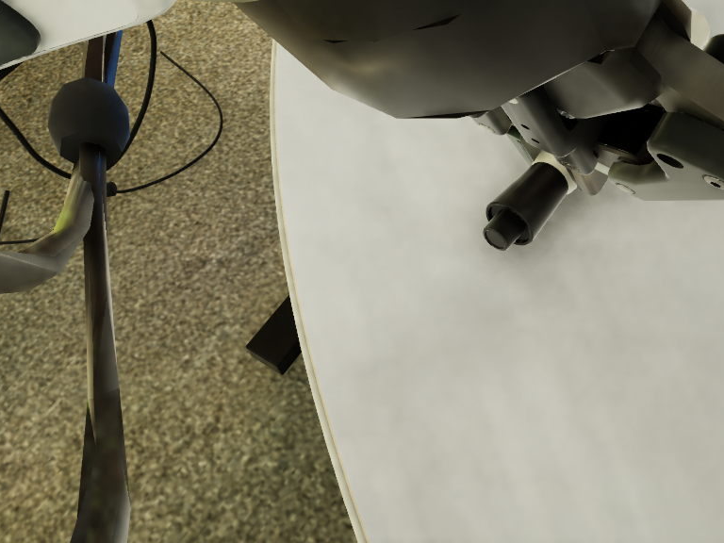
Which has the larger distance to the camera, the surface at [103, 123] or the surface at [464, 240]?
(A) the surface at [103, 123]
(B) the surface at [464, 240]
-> (B)
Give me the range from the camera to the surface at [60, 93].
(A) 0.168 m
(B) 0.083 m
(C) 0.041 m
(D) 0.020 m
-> (A)
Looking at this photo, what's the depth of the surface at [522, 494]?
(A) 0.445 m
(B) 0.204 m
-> (B)
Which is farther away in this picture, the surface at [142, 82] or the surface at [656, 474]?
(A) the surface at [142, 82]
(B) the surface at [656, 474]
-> (A)
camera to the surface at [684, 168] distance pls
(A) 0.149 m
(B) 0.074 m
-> (A)
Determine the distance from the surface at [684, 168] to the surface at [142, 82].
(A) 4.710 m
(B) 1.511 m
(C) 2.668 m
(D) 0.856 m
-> (B)
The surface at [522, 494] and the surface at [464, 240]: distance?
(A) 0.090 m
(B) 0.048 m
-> (A)
